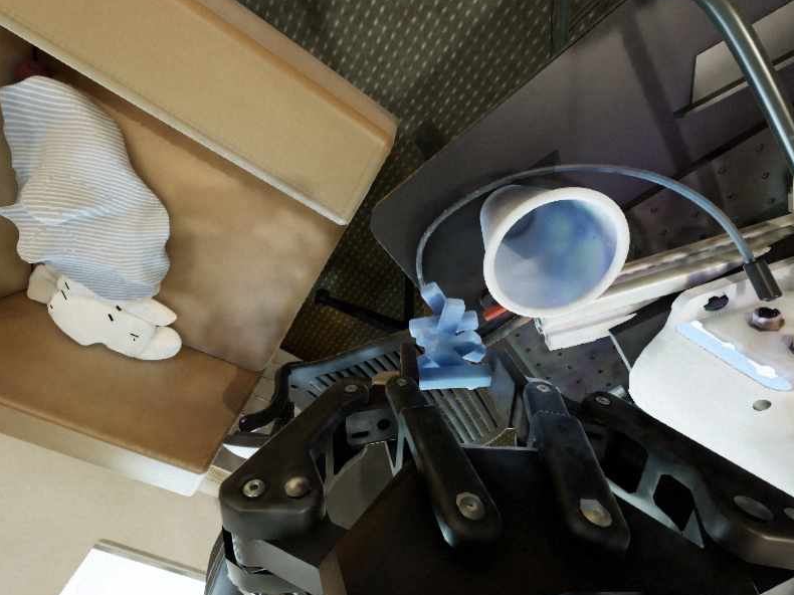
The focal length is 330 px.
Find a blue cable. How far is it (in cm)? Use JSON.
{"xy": [642, 173], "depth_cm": 22.3}
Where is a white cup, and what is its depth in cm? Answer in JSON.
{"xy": [582, 252], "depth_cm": 23.8}
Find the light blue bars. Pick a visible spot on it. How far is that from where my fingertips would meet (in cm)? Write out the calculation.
Where the fingertips would meet: pixel (451, 362), depth ~ 17.0 cm
Light blue bars: pixel (453, 373), depth ~ 16.2 cm
Ahead = object depth - fingertip depth = 16.2 - 17.0 = -0.8 cm
Right of the fingertips ~ 0.0 cm
Down from the fingertips ~ 0.5 cm
Total distance = sqrt(ahead**2 + right**2 + down**2) = sqrt((-0.8)**2 + 0.0**2 + 0.5**2) = 0.9 cm
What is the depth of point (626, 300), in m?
0.282
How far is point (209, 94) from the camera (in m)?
0.311
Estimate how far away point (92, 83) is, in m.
0.509
